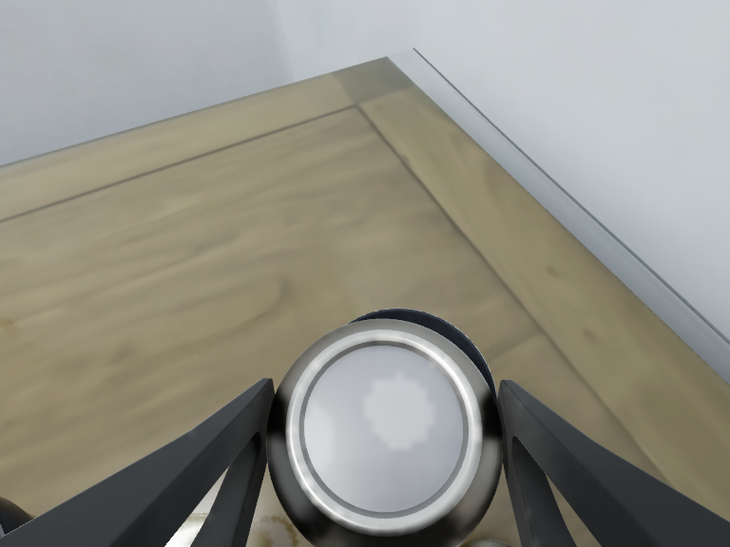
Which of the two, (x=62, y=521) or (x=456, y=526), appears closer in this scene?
(x=62, y=521)

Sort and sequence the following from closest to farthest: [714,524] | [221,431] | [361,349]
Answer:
[714,524], [221,431], [361,349]

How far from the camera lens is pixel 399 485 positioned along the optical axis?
0.089 metres

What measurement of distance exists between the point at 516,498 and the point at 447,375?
33 mm

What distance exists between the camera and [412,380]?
103mm

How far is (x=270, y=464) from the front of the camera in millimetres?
96

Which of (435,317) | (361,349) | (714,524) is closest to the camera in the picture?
(714,524)

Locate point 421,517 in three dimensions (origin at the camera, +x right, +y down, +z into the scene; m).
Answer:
(0.013, 0.054, 0.084)

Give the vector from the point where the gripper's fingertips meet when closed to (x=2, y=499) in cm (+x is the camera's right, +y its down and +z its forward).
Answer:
(-11.4, 3.1, 0.2)

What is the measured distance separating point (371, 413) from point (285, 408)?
2.2cm

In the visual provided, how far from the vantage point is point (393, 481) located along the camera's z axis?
9.0 centimetres

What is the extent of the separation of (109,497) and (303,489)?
1.65 inches

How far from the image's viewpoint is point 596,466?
6.4 centimetres

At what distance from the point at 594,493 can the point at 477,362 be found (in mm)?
64

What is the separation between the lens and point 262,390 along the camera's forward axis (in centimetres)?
10.3

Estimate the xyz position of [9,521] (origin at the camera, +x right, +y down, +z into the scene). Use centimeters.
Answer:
(-9.9, 6.9, 10.6)

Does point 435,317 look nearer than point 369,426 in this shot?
No

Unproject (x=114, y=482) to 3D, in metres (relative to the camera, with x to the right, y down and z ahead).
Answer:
(-0.041, 0.034, 0.063)

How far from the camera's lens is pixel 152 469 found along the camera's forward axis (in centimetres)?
6.6

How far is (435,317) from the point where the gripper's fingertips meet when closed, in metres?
0.035

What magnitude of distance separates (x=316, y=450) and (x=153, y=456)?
0.122 feet

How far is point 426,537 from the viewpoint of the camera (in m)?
0.084

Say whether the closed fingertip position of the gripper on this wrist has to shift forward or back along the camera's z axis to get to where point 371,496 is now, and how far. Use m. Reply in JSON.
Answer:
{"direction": "back", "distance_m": 0.024}

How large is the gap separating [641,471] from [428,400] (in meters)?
0.047

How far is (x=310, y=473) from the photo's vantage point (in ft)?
0.297

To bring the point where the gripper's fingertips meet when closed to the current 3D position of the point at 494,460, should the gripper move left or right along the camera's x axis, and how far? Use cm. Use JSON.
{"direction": "right", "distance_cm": 2.6}

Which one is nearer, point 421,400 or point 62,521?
point 62,521
